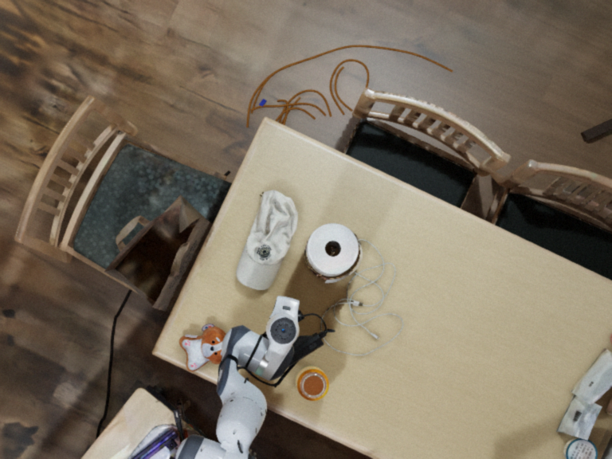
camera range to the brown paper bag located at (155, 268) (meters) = 4.83
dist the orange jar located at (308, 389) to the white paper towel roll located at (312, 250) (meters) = 0.48
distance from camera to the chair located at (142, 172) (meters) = 4.84
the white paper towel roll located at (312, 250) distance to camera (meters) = 4.25
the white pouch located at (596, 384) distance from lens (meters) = 4.42
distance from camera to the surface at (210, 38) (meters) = 5.33
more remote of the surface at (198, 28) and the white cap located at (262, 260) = surface at (198, 28)
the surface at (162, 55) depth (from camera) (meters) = 5.32
